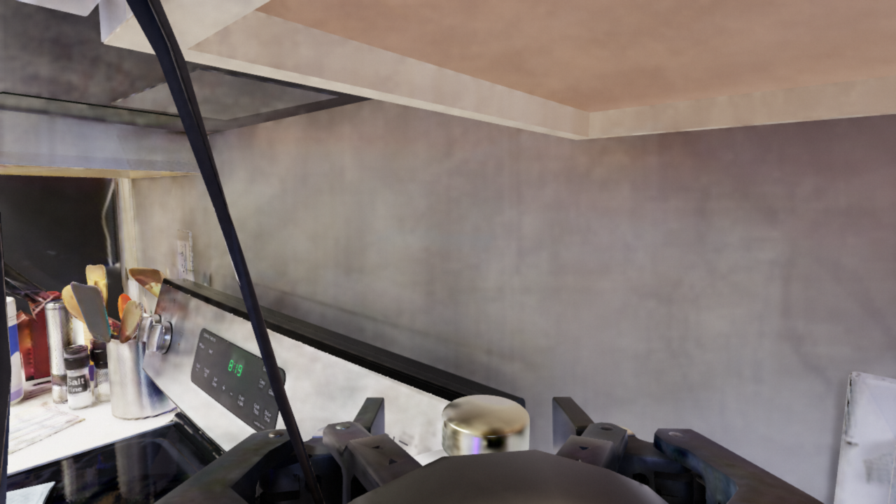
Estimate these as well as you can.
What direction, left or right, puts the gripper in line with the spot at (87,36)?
Looks like left.

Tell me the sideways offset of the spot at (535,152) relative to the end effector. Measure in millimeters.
About 67 mm to the right.

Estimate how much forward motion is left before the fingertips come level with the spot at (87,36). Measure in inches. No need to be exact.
Close to 6 in.

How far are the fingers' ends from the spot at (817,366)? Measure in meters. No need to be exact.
0.23 m, roughly.

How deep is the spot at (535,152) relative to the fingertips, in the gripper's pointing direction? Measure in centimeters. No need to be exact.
20 cm from the fingertips.

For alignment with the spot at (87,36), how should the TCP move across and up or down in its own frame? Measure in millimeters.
Go 280 mm to the left and 234 mm up.

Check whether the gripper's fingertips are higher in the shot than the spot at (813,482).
Yes.

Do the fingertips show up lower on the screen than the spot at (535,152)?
Yes.

